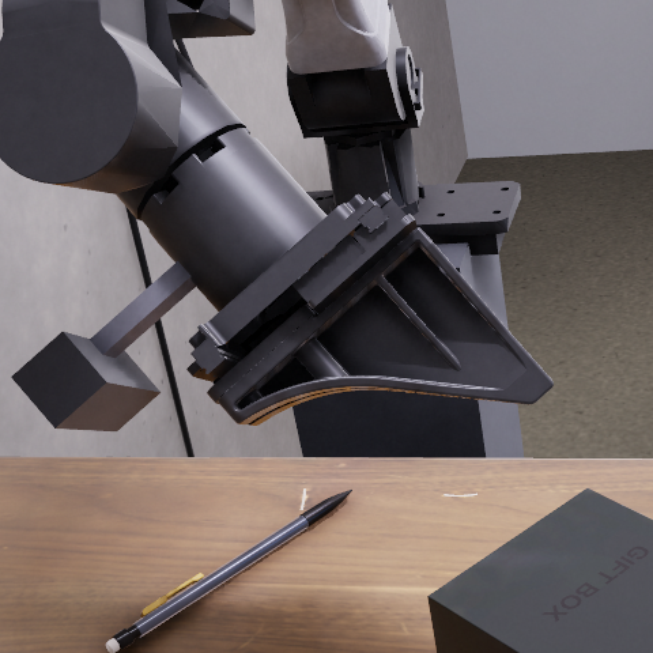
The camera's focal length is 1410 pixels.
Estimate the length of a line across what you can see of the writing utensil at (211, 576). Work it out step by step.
Physical span: about 14.3 cm
Edge pixels: (106, 646), (340, 492)
Span in the image = sqrt((340 - 106)^2 + (646 - 492)^2) = 280 px
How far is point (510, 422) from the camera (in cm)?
113.2
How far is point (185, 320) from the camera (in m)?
1.882
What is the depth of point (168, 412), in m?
1.823
